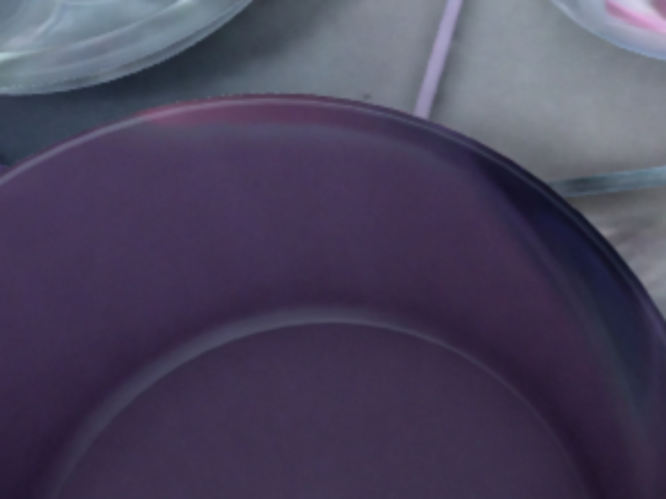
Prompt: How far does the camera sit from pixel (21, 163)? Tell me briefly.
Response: Approximately 32.5 centimeters.

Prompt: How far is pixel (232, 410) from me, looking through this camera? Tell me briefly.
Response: Approximately 38.5 centimeters.

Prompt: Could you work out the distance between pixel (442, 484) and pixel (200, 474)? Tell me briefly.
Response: 6.7 centimeters or so.

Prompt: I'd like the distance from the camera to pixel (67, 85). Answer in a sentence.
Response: I'd estimate 39.8 centimeters.

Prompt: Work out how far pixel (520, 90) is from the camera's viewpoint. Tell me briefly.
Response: Around 41.0 centimeters.

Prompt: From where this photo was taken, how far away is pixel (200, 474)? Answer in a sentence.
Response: The depth is 38.0 centimeters.

